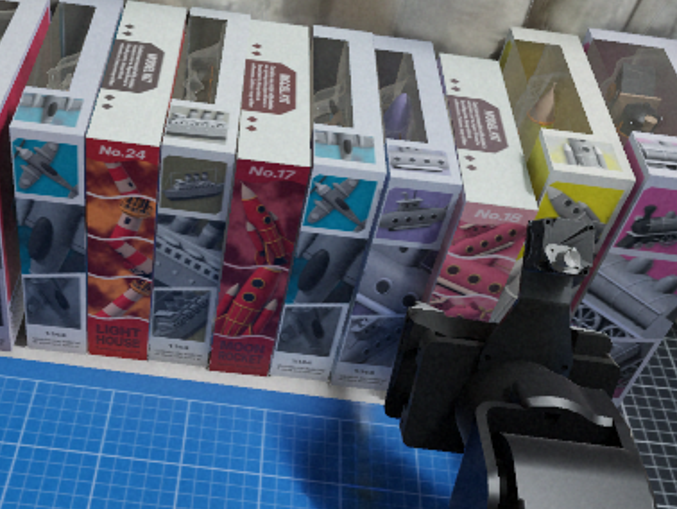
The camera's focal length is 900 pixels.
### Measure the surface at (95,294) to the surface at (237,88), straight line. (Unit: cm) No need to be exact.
16 centimetres

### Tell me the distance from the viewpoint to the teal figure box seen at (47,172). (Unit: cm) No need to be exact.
49 centimetres

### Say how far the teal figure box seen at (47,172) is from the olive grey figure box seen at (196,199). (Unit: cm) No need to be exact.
8 centimetres

